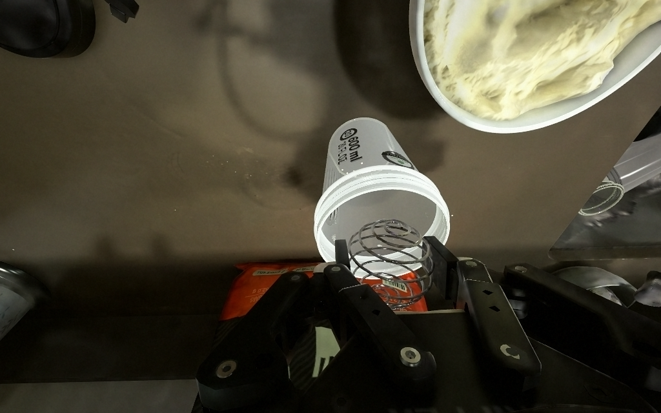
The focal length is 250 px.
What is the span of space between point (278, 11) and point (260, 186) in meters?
0.17

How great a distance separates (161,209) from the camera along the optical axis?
0.33 meters

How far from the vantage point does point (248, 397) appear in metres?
0.07

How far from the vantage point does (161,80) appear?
22.9 cm

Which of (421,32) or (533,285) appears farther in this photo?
(421,32)

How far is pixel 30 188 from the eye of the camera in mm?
302

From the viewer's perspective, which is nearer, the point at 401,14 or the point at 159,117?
the point at 401,14

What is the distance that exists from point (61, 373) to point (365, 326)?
0.62 m

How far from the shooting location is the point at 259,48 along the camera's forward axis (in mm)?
215

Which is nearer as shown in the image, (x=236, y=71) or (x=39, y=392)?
(x=236, y=71)

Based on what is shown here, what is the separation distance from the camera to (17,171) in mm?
287

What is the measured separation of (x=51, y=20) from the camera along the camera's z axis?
0.18 m

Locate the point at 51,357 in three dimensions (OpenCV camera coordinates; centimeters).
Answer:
(-48.3, 26.1, 44.0)

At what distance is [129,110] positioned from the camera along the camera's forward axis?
0.25 meters

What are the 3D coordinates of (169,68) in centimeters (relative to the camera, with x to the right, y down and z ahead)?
(-14.2, -12.1, 22.4)

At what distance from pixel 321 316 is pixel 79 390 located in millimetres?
565

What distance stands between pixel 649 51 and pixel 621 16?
29 mm

